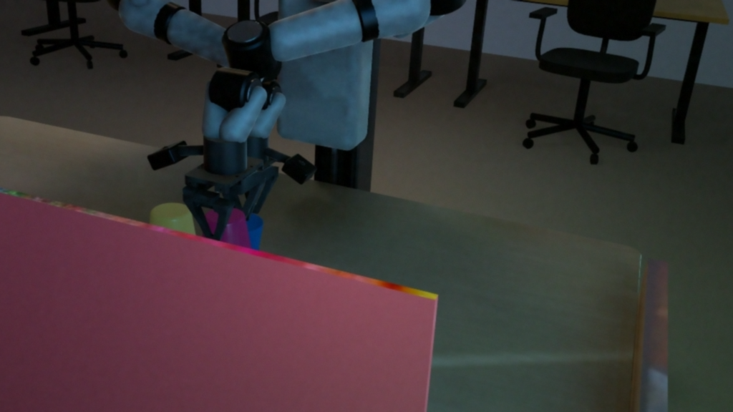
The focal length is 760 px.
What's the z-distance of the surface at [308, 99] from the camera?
approximately 1.44 m
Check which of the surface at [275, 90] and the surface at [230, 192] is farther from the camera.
the surface at [275, 90]
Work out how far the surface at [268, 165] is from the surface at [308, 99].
approximately 0.26 m
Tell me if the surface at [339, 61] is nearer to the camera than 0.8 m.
no
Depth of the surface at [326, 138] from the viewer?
approximately 1.46 m
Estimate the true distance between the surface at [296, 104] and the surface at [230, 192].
approximately 0.48 m
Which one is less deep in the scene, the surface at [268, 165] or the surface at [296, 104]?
the surface at [268, 165]
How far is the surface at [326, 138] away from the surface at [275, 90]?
approximately 0.27 m
